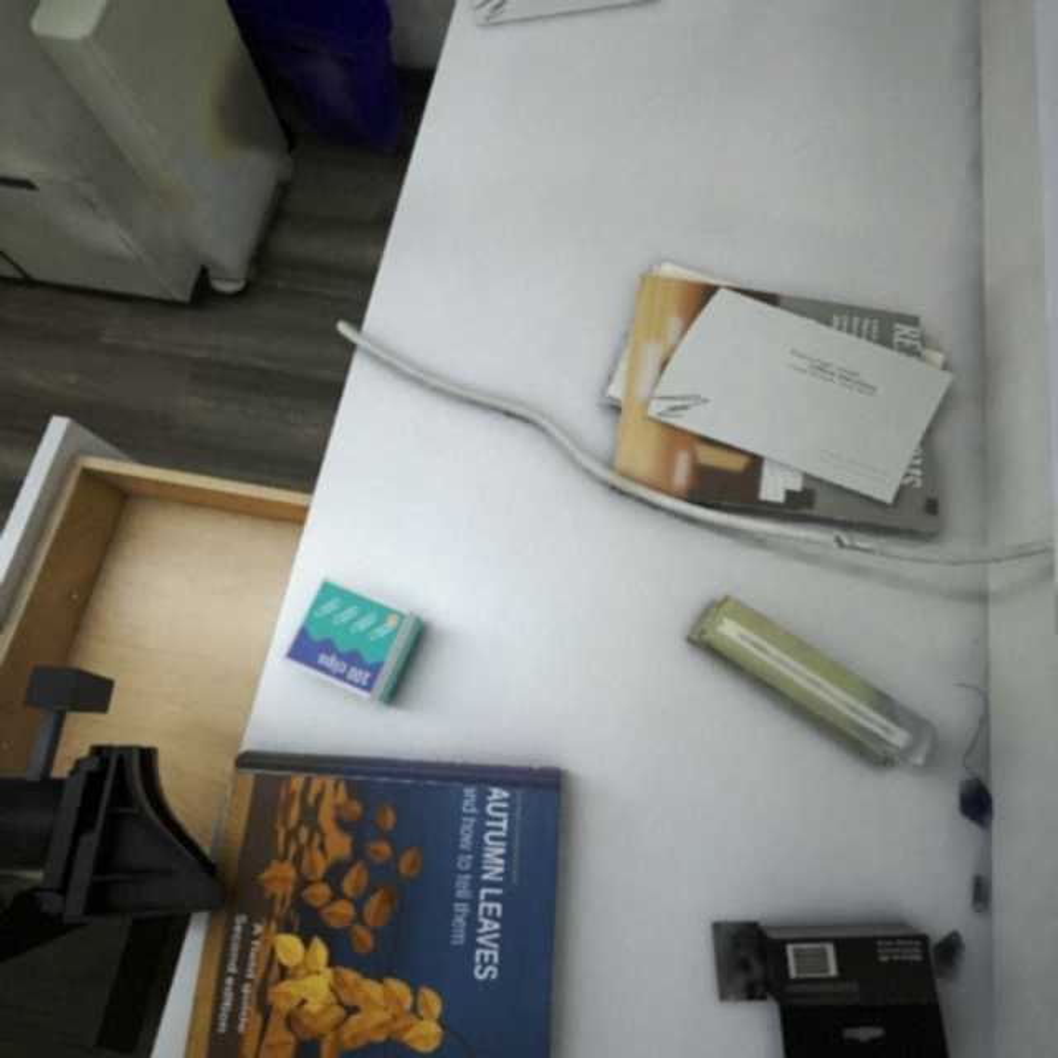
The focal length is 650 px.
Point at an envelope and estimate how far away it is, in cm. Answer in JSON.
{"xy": [734, 390], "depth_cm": 57.2}
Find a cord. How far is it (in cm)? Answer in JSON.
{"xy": [1047, 544], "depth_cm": 44.6}
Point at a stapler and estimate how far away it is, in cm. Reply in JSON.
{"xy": [724, 637], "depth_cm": 48.8}
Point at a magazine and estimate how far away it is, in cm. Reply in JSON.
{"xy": [744, 483], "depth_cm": 55.1}
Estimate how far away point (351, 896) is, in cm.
44.9
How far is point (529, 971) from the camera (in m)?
0.434
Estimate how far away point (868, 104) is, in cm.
69.5
